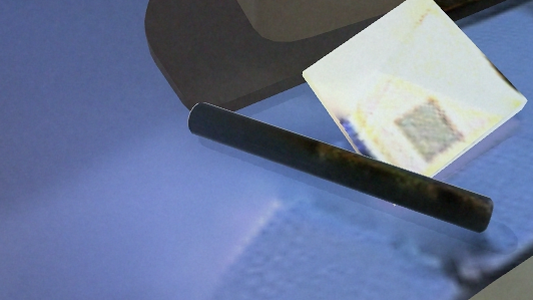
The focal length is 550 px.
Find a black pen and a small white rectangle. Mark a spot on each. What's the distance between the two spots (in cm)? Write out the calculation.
Black pen: pixel (344, 169), depth ≈ 22.0 cm
Small white rectangle: pixel (406, 57), depth ≈ 26.8 cm
Gap in the image plane ≈ 6.0 cm
Depth gap = 26.8 - 22.0 = 4.8 cm
Total distance = sqrt(gap in the image plane^2 + depth gap^2) = sqrt(6.0^2 + 4.8^2) = 7.7 cm
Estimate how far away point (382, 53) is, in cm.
26.9
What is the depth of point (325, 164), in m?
0.222
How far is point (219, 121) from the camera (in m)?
0.232
